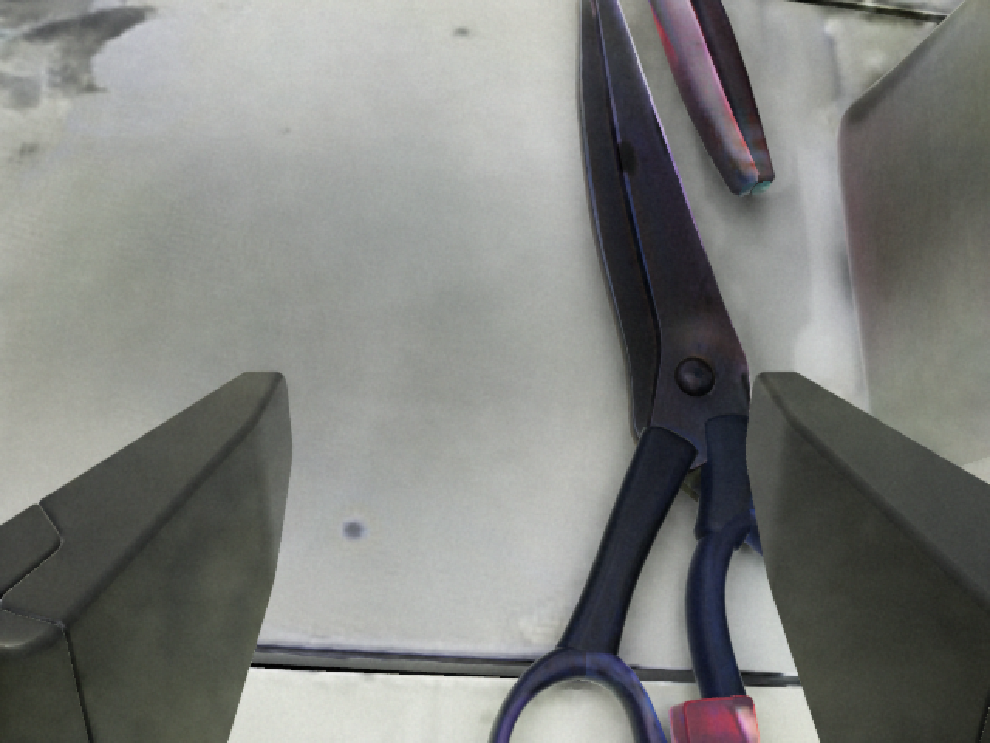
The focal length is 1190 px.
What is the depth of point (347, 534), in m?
0.247
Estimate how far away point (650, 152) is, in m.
0.286
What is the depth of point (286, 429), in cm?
12.1
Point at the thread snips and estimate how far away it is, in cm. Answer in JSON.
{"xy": [723, 118], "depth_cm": 29.0}
